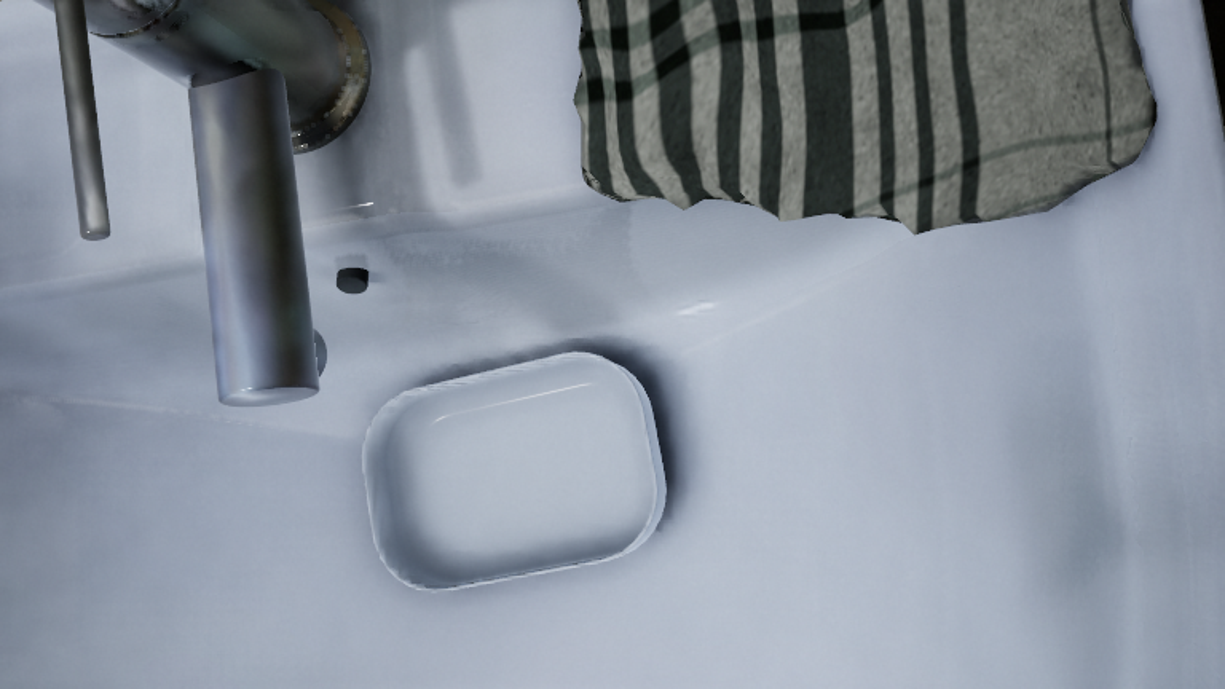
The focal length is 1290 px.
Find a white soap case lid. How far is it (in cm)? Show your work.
Location: (449, 447)
Opposite edges: (493, 370), (531, 575)
Size in pixels = √((531 − 493)² + (575 − 370)²) = 208 px
Physical size ≈ 8.2 cm
Distance = focal length × physical size / size in pixels = 1290 × 8.2 / 208 = 50.9 cm
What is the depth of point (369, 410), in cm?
53.7
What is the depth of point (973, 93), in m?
0.37
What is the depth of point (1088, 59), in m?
0.36
